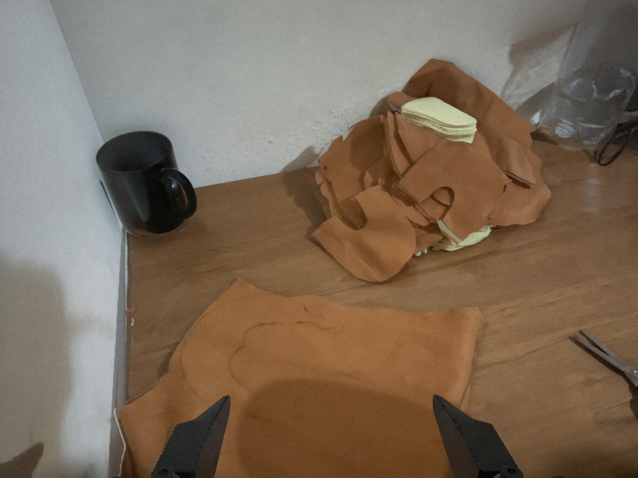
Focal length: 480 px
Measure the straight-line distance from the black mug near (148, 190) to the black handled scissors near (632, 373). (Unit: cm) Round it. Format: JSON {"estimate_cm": 53}
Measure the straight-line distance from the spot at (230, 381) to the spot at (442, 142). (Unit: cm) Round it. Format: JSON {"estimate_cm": 38}
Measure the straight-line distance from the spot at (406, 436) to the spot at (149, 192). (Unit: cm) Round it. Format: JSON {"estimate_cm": 37}
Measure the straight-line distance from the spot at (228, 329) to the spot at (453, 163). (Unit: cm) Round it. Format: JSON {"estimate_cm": 33}
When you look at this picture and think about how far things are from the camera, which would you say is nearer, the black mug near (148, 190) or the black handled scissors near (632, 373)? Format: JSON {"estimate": "black handled scissors"}
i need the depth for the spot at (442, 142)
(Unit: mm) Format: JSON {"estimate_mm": 607}
